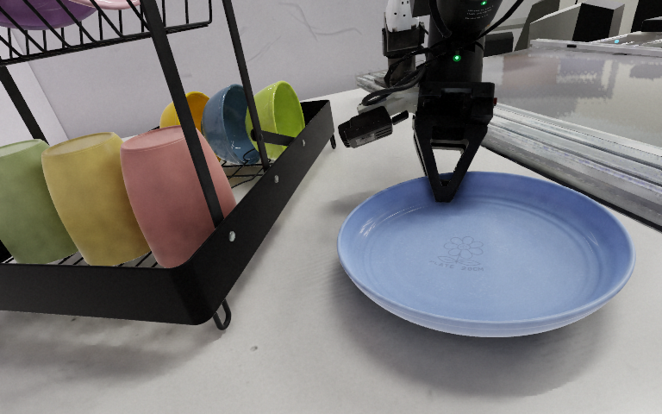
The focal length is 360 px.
The distance of the spot at (204,261) from the blue plate at pixel (465,285) is about 181 millimetres.
Of the spot at (350,304) and the spot at (458,323), nearest the camera position is the spot at (458,323).
In camera coordinates, the blue plate at pixel (465,285) has a depth of 251 millimetres.
The range from the camera to the spot at (12,391) is 247 millimetres.
distance from the spot at (350,304) to the spot at (321,352) is roughly 45 millimetres
Seen from the camera, the spot at (519,332) lies at a depth of 190 millimetres.
Measured from the camera, the spot at (204,261) is 239 millimetres away.
Relative to the camera, the spot at (321,352) sits at a depth of 236 millimetres.
